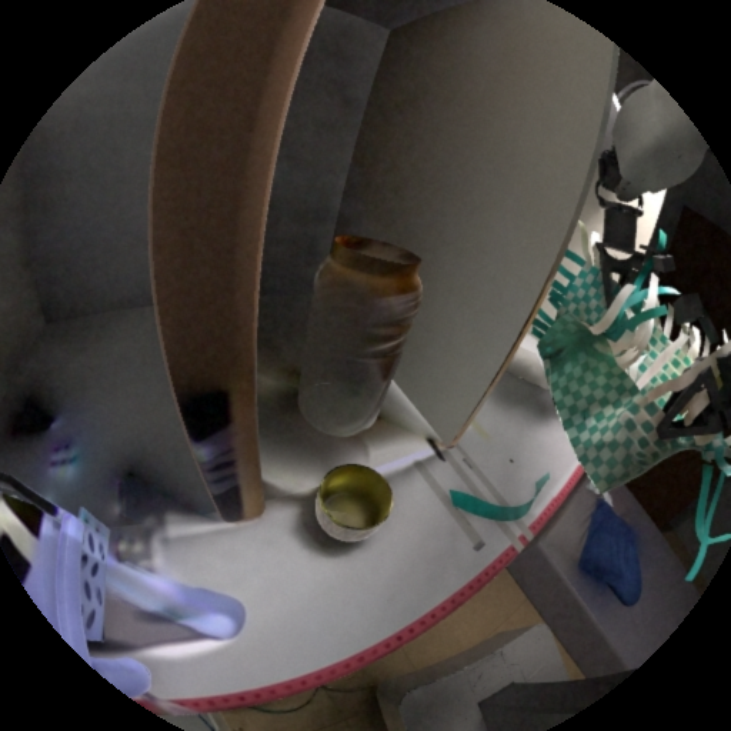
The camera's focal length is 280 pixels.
[request] So how far is the brown board @ (223, 212) from the cup @ (353, 508) (mm)? Just the number.
[reply] 213
[request] Determine the distance from the blue cloth @ (614, 553) to the point at (494, 517). Give it in mm. Just the number.
[reply] 1138
[request] Depth reading at the point at (616, 217) (mm)? Just the number.
[reply] 247
[request] Given the cup @ (353, 508) and the brown board @ (223, 212), return the one closer to the camera.
[reply] brown board
[request] Looking at this photo, what's the depth of the translucent jar @ (369, 294) (mm)? Just the number.
[reply] 176
[request] Could you estimate how far the blue cloth @ (614, 553) is from the camera (mm)? Just the number.
[reply] 618
[request] Which is the more faraway one, the point at (588, 376) or the point at (176, 293)?
[reply] point at (588, 376)
